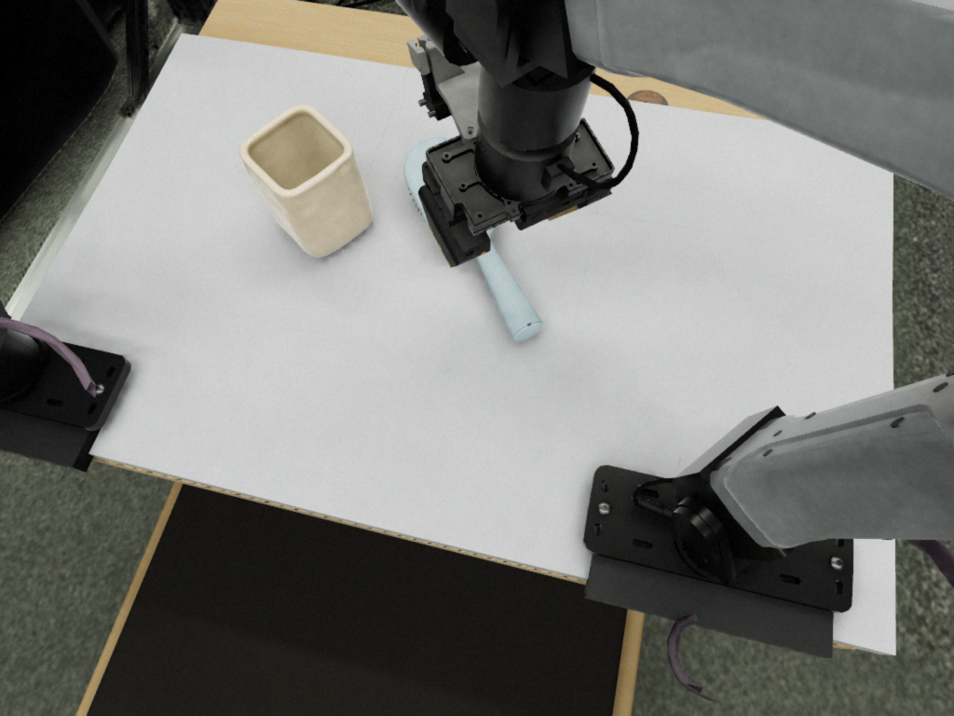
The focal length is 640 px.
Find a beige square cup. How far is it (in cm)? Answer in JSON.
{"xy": [338, 209], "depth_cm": 58.5}
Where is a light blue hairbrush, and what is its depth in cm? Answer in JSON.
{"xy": [511, 311], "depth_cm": 57.1}
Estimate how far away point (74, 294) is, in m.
0.629
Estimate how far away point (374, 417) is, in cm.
56.7
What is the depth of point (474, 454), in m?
0.550
